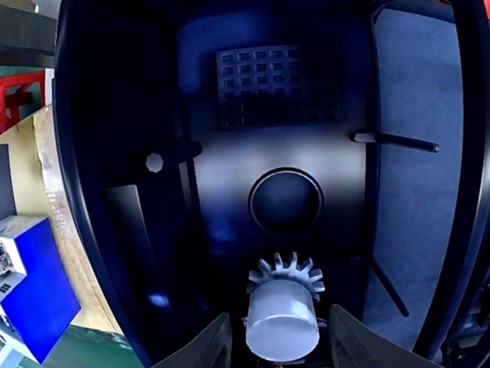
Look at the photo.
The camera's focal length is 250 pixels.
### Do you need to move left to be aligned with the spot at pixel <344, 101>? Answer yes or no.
no

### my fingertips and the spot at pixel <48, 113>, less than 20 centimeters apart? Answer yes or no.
no

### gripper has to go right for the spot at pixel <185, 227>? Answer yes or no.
no

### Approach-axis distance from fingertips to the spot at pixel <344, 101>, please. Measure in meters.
around 0.015 meters

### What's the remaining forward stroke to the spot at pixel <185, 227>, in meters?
around 0.011 meters

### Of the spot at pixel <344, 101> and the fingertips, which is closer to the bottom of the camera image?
the fingertips

